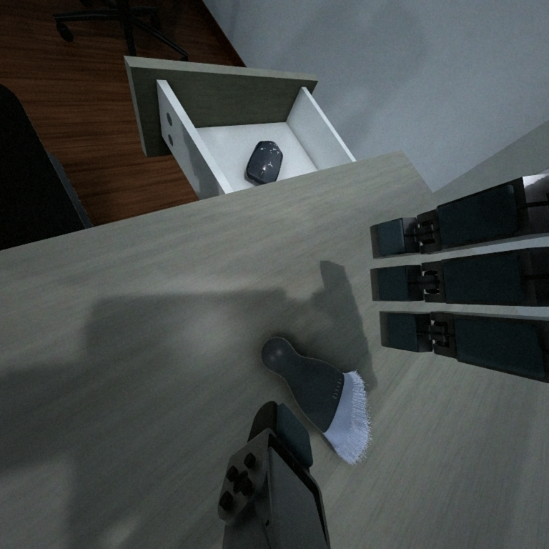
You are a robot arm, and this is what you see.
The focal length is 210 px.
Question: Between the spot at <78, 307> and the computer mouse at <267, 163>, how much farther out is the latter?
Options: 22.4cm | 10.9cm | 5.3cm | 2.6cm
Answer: 22.4cm

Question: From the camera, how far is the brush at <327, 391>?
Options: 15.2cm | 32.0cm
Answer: 15.2cm

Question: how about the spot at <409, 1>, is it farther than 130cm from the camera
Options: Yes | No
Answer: No

